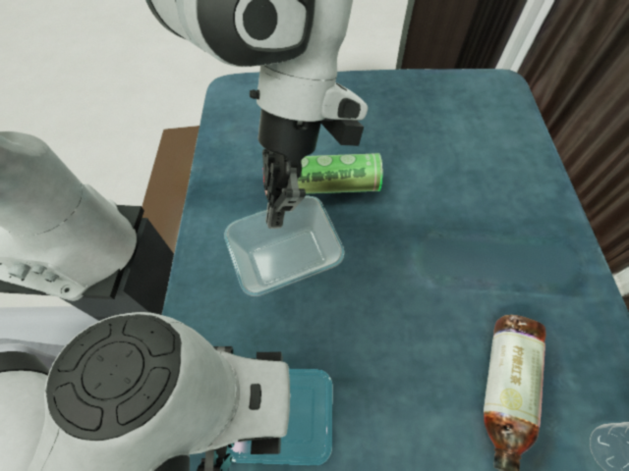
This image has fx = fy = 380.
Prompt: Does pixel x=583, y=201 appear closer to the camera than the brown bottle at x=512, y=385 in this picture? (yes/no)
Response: no

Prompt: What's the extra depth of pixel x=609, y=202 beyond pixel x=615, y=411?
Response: 0.418 m

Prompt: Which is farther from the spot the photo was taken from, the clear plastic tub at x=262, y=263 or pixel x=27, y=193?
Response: the clear plastic tub at x=262, y=263

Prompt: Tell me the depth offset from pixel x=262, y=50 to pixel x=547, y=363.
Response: 0.213 m

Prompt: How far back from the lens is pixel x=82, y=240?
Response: 0.545 m

